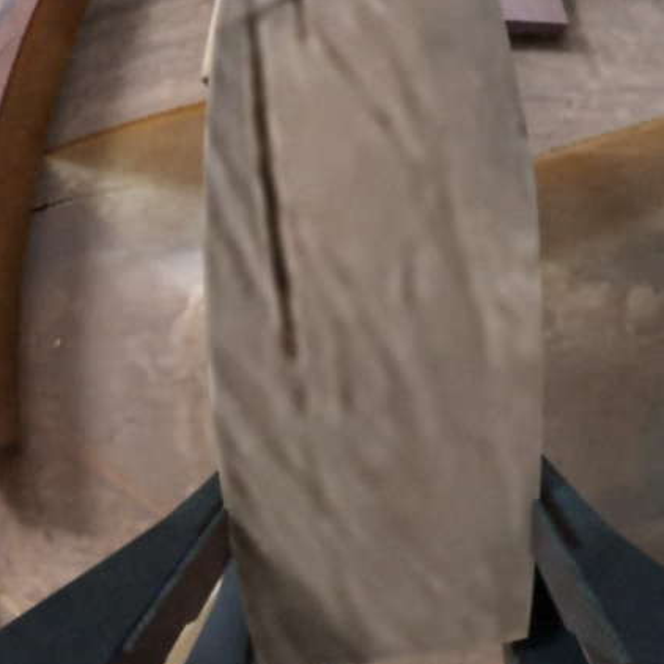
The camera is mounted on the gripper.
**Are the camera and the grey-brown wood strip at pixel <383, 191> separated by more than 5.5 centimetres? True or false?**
true

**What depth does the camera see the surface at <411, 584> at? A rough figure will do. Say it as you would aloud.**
seven centimetres

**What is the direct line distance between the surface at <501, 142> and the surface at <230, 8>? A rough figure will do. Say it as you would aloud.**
six centimetres

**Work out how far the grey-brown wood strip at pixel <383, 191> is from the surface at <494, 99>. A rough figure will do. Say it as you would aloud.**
three centimetres

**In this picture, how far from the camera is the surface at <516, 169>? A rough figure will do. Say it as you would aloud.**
seven centimetres

